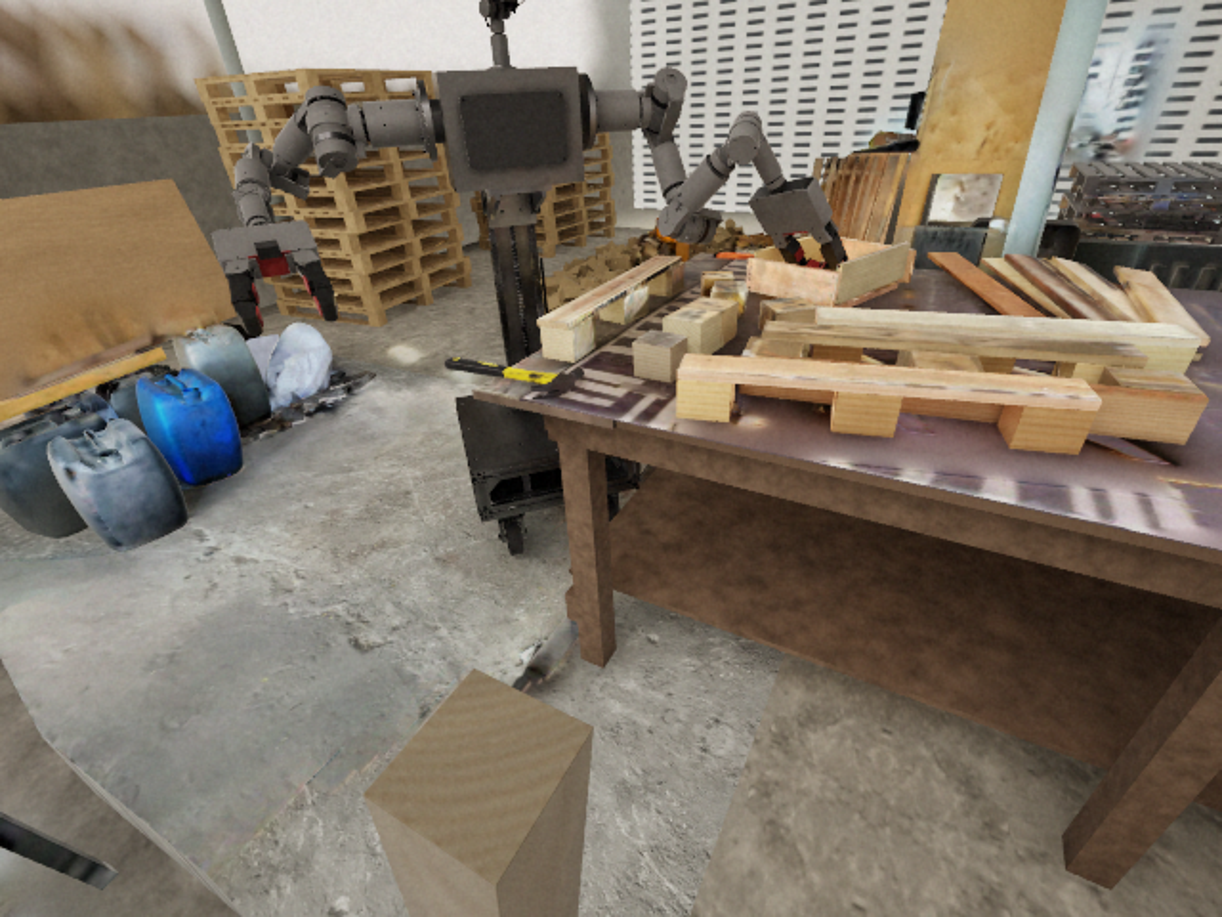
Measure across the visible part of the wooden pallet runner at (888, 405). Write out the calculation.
True size ~ 11.0 cm
Edges: (886, 437), (891, 367)
Size in the image = sqrt((891 - 886)**2 + (437 - 367)**2) = 70 px
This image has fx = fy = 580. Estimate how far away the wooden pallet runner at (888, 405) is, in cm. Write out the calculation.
Depth = focal length * true size / size in the image = 580 * 11.0 / 70 = 91.1 cm
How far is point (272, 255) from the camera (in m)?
1.12
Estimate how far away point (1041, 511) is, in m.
0.74
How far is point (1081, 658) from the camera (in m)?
1.22
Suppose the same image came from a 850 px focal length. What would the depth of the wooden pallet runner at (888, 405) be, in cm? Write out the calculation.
Depth = focal length * true size / size in the image = 850 * 11.0 / 70 = 133.6 cm
